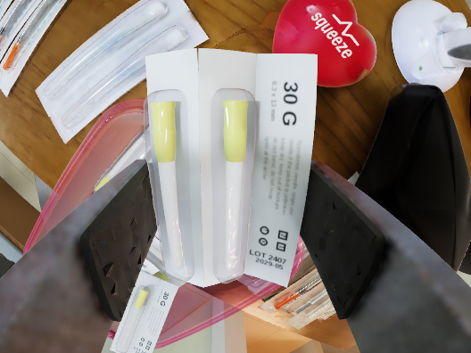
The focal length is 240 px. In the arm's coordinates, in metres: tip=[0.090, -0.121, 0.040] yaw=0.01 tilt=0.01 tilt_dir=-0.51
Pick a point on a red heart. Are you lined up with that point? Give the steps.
Red heart: pixel (319, 25)
Spot straight below the gripper: (225, 166)
Offset right in the picture ~ 0.052 m
Offset up in the picture ~ 0.073 m
Picture right, in the arm's axes = (cos(yaw), sin(yaw)) = (cos(0.01), sin(0.01)) = (1.000, 0.010)
Picture up, in the arm's axes = (-sin(yaw), cos(yaw)) = (-0.010, 1.000)
Move = offset right * picture right + offset up * picture up = 0.052 * (1.000, 0.010) + 0.073 * (-0.010, 1.000) = (0.051, 0.074) m
New position = tip + move = (0.090, -0.121) + (0.051, 0.074) = (0.141, -0.047) m
Length of the move = sqrt(0.051**2 + 0.074**2) = 0.090 m
Lined up (within 0.02 m)? 0.090 >= 0.02, so no
